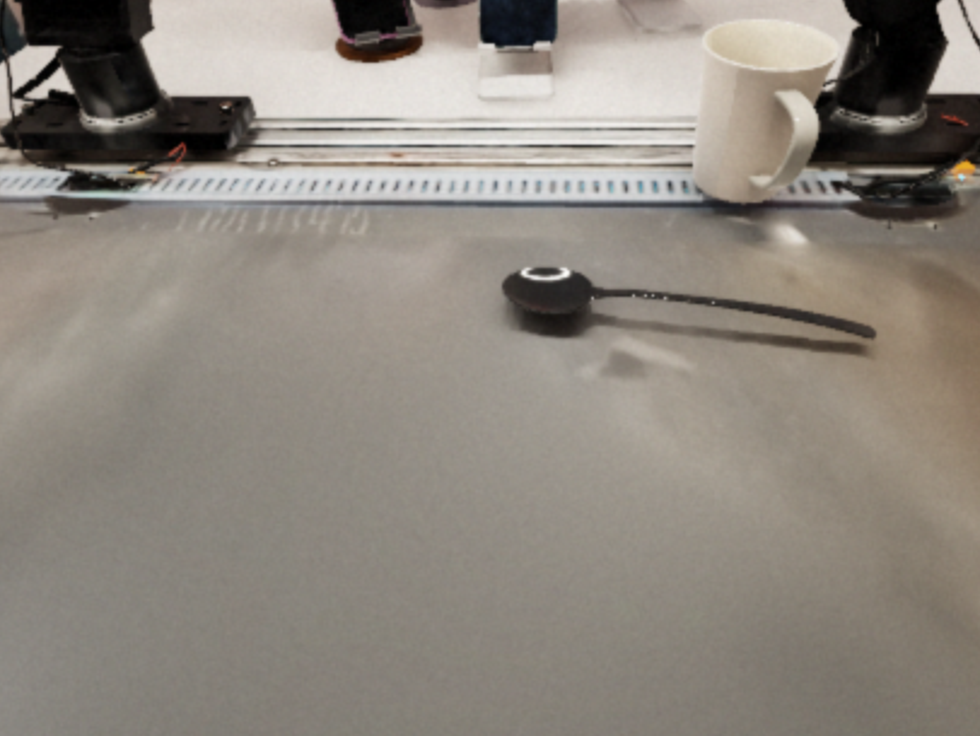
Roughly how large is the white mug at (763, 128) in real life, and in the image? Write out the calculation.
Real span: about 12.1 cm
Edges: (757, 202), (773, 19)
Span in the image = sqrt((773 - 757)^2 + (202 - 19)^2) = 184 px
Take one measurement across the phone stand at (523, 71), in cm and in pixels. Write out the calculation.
Real span: about 7.3 cm
Edges: (477, 71), (552, 71)
Span in the image = 552 - 477 = 75 px
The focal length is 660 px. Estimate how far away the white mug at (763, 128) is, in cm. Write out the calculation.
Distance from the camera = focal length * real span / span in the image = 660 * 12.1 / 184 = 43.4 cm
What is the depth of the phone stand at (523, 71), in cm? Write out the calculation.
Distance from the camera = focal length * real span / span in the image = 660 * 7.3 / 75 = 64.2 cm
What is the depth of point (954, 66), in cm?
63.1
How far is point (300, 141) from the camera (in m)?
0.58
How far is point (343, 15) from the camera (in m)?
0.66
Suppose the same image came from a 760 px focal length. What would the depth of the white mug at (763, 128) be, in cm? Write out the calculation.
Distance from the camera = focal length * real span / span in the image = 760 * 12.1 / 184 = 50.0 cm
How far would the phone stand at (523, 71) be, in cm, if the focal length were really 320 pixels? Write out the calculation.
Distance from the camera = focal length * real span / span in the image = 320 * 7.3 / 75 = 31.1 cm
